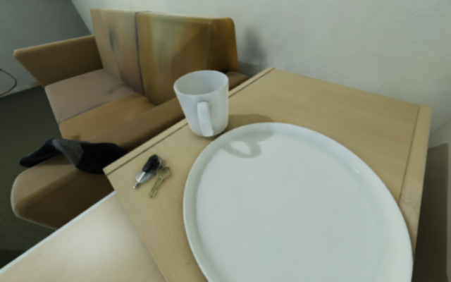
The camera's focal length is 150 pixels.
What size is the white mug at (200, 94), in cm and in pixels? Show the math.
Physical span ≈ 12.4 cm
Edges: (200, 70), (200, 136)
Apparent span = 136 - 70 = 66 px
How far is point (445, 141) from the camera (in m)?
0.40
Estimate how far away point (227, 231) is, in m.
0.19
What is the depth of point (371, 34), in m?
0.45
